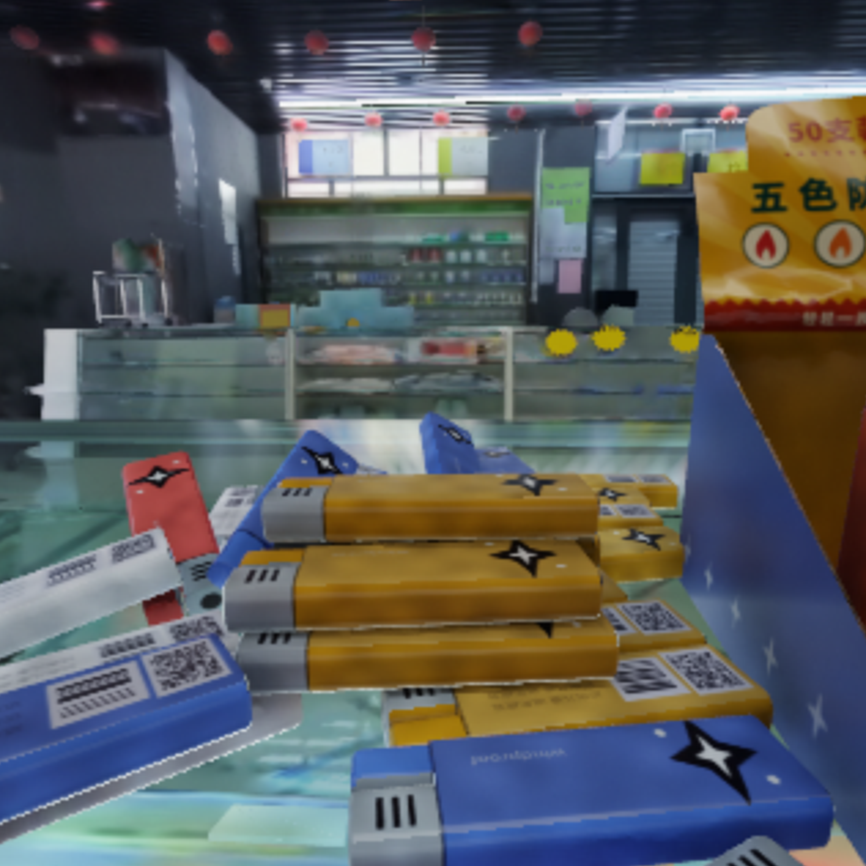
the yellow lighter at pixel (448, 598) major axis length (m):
0.081
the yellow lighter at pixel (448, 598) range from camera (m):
0.132
